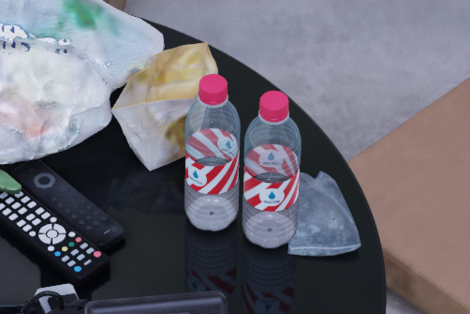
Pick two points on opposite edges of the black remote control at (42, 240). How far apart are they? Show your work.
Physical size: about 5.0 cm
Edges: (33, 252), (59, 218)
Size in the image = sqrt((59 - 33)^2 + (252 - 218)^2) = 43 px
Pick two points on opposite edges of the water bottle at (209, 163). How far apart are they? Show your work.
Physical size: about 5.8 cm
Edges: (185, 163), (238, 163)
Size in the image = 238 - 185 = 53 px
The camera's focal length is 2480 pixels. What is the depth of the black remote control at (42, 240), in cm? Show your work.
Distance from the camera = focal length * physical size / size in the image = 2480 * 5.0 / 43 = 288.4 cm
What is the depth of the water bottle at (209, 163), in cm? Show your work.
Distance from the camera = focal length * physical size / size in the image = 2480 * 5.8 / 53 = 271.4 cm
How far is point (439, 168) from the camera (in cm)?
332.7
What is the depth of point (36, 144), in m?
2.78
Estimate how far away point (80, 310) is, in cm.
237.6
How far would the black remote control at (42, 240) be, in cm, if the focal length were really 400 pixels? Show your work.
Distance from the camera = focal length * physical size / size in the image = 400 * 5.0 / 43 = 46.5 cm
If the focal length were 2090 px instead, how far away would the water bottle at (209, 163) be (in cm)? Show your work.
Distance from the camera = focal length * physical size / size in the image = 2090 * 5.8 / 53 = 228.7 cm
